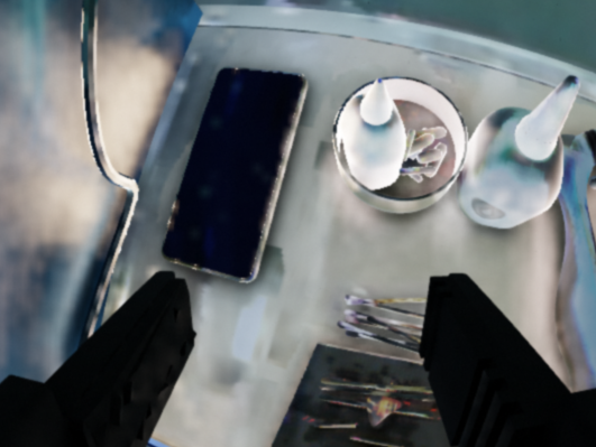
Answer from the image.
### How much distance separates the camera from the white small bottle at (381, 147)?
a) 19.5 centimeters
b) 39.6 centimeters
a

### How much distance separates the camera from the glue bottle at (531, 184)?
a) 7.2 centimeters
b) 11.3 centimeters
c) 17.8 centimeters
c

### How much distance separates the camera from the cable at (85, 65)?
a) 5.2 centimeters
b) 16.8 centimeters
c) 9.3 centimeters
b

